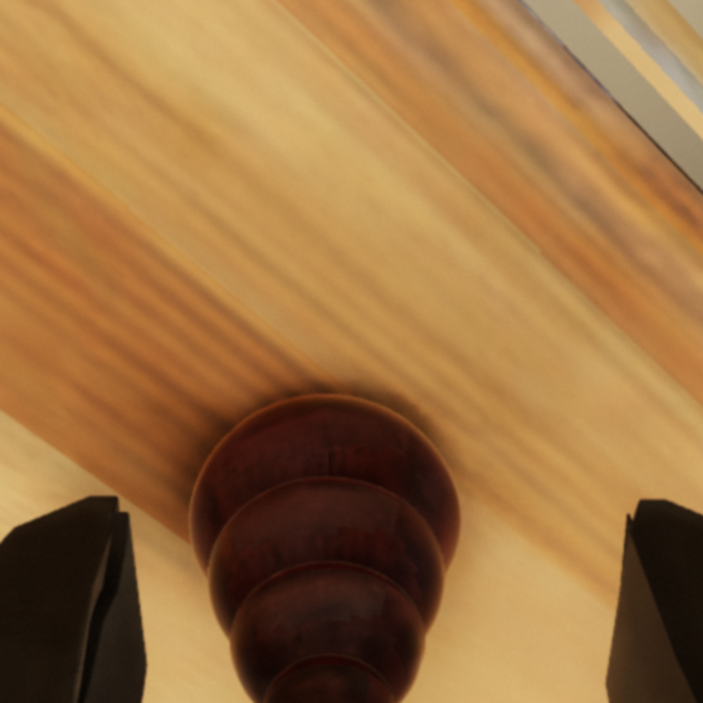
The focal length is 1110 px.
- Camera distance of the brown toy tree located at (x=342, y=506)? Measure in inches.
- 4.8 in
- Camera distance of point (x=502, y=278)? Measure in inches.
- 5.3 in
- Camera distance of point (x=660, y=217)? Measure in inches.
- 5.2 in
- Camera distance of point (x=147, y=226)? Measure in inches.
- 5.2 in
